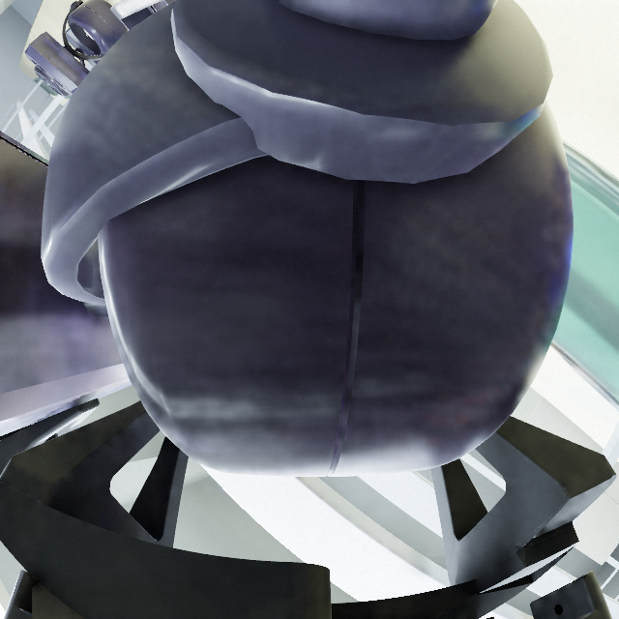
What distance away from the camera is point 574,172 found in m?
0.195

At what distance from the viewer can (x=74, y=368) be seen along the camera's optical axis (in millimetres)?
83

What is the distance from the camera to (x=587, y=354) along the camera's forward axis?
0.405 meters

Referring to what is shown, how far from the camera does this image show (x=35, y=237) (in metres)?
0.069

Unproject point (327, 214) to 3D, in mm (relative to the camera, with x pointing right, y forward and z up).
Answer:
(2, 30, 10)

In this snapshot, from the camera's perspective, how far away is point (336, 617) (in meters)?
0.051

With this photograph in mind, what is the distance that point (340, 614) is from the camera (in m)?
0.052

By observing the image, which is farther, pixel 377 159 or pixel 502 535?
pixel 502 535

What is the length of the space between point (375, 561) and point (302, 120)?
267 mm

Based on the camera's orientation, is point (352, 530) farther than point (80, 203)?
Yes

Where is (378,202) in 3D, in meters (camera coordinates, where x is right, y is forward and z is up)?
(0.007, 0.030, 0.011)

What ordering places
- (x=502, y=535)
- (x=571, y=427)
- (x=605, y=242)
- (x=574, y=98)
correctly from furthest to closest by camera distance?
(x=571, y=427)
(x=605, y=242)
(x=574, y=98)
(x=502, y=535)

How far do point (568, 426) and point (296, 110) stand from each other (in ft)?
6.419

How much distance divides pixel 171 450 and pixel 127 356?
0.243 ft

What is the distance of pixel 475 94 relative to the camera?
0.60 inches

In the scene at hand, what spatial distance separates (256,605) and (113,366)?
0.111 meters

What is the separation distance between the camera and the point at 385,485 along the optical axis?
47.2cm

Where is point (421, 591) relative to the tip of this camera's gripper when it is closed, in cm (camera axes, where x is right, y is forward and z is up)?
(8.9, 4.6, -19.4)

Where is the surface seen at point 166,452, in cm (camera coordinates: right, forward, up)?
(-5.0, 9.3, -5.0)

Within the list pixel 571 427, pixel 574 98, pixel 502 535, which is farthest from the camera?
pixel 571 427

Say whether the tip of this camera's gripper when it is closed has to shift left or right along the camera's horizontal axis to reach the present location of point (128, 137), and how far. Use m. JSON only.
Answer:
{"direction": "left", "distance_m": 0.016}

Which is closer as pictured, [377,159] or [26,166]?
[377,159]

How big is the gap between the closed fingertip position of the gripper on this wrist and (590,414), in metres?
0.936

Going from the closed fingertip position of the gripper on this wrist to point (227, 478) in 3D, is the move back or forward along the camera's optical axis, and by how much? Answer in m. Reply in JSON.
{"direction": "forward", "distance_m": 0.112}

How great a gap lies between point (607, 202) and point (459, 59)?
33.4cm

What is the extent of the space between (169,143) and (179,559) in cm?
5.2

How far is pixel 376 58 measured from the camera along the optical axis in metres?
0.015
